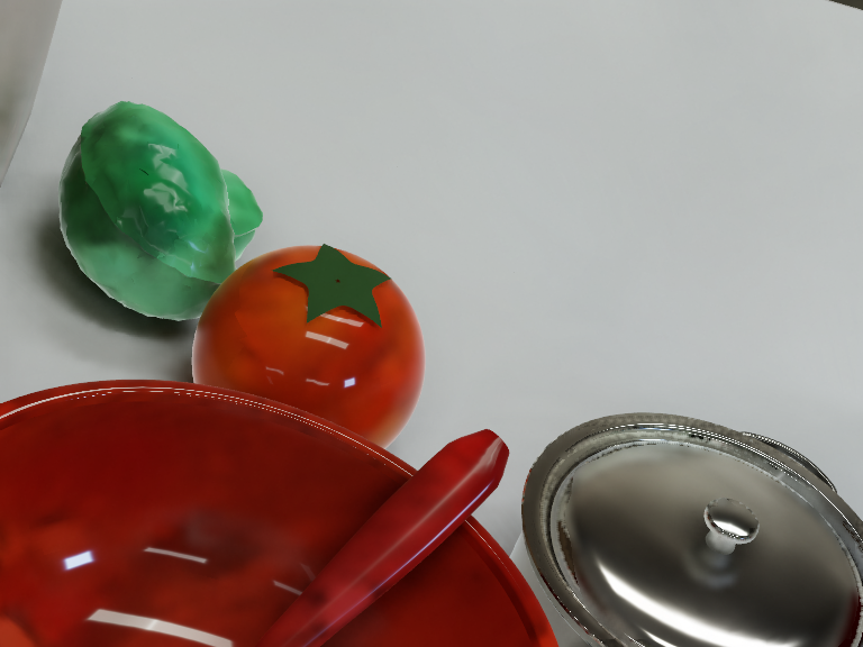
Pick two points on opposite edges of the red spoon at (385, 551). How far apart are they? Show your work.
Physical span ~ 1.6 cm
Opposite edges: (361, 526), (407, 573)
Span in the image = sqrt((407 - 361)**2 + (573 - 526)**2) = 66 px
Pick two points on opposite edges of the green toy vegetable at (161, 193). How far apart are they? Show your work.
Physical span ~ 4.7 cm
Opposite edges: (94, 282), (201, 143)
Span in the image = sqrt((201 - 94)**2 + (282 - 143)**2) = 175 px
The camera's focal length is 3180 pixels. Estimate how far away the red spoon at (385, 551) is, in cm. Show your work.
Distance from the camera = focal length * physical span / span in the image = 3180 * 1.6 / 66 = 77.1 cm
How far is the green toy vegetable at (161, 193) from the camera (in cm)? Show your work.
Distance from the camera = focal length * physical span / span in the image = 3180 * 4.7 / 175 = 85.4 cm
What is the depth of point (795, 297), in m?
0.954
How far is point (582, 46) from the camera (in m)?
1.019
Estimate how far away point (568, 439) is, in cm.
80.2
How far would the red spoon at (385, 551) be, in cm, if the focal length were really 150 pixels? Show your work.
Distance from the camera = focal length * physical span / span in the image = 150 * 1.6 / 66 = 3.6 cm
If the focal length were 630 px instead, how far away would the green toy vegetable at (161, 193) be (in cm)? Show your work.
Distance from the camera = focal length * physical span / span in the image = 630 * 4.7 / 175 = 16.9 cm
